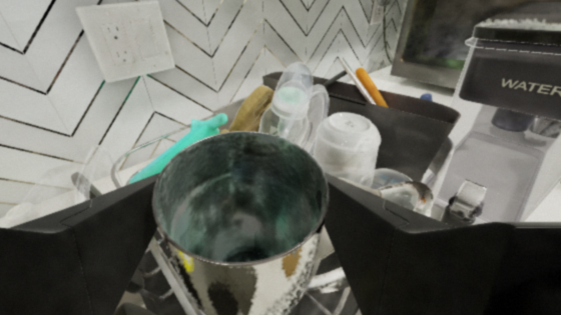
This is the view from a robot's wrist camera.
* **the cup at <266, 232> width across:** 0.061 m.
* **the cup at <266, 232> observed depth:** 0.155 m.
